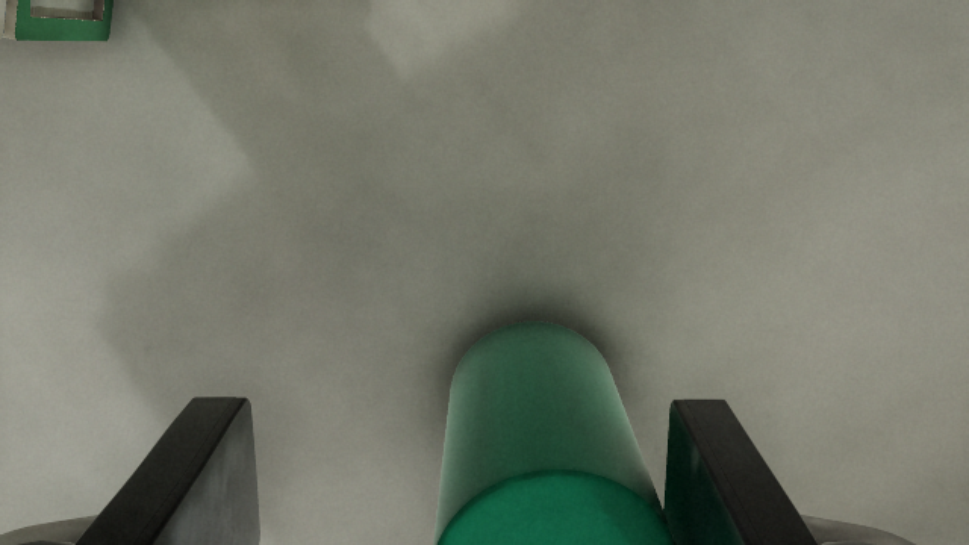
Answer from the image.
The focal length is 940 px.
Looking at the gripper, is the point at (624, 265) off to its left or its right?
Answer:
right
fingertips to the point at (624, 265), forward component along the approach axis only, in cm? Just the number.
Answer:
4.1
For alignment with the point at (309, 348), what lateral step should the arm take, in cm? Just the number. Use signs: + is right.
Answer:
-2.8
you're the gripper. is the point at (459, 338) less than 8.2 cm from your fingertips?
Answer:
Yep
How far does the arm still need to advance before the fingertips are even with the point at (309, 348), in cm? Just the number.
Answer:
4.2
